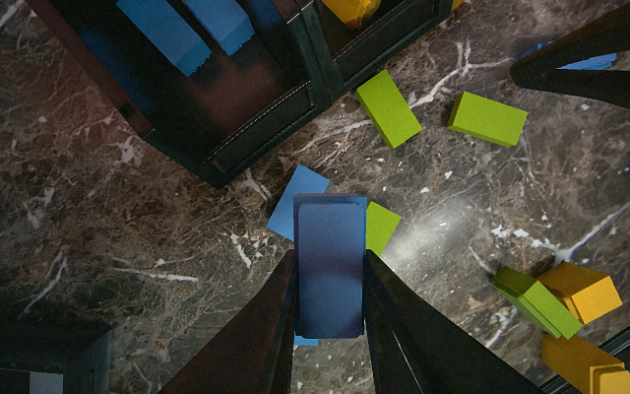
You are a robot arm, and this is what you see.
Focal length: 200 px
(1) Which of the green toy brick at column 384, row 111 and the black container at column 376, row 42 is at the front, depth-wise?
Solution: black container
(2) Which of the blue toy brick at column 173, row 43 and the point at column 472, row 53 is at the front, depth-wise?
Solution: blue toy brick at column 173, row 43
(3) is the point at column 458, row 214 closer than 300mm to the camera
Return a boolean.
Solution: true
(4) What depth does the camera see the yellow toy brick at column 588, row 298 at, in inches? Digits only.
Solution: 7.1
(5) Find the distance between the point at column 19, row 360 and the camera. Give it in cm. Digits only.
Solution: 16.8
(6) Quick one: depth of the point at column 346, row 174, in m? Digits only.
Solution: 0.201
